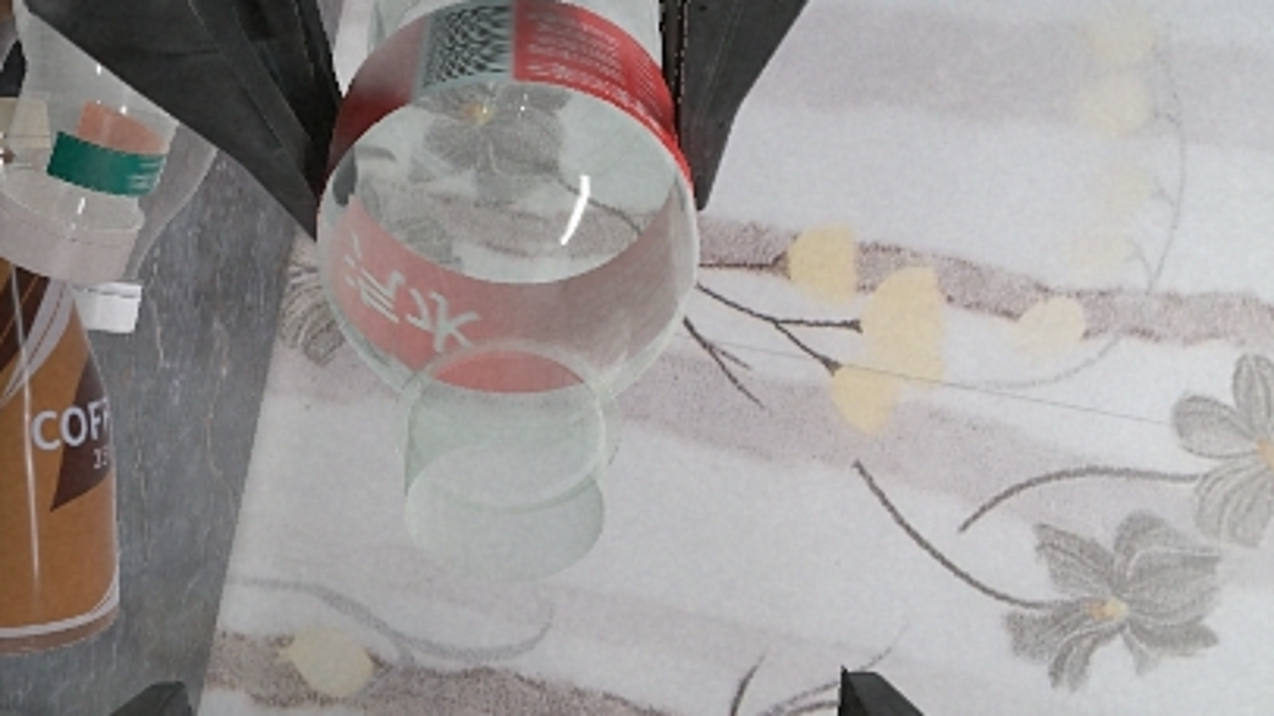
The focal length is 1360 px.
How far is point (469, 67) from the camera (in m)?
0.205
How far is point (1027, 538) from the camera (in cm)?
69.3
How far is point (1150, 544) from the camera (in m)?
0.684
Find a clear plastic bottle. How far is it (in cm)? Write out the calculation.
Pixel: (440, 183)
Edges: (323, 290), (699, 227)
Size in pixels = √((699 − 323)² + (290 − 227)²) = 381 px
Real size ≈ 5.9 cm
Depth = focal length × real size ÷ size in pixels = 1360 × 5.9 ÷ 381 = 21.1 cm
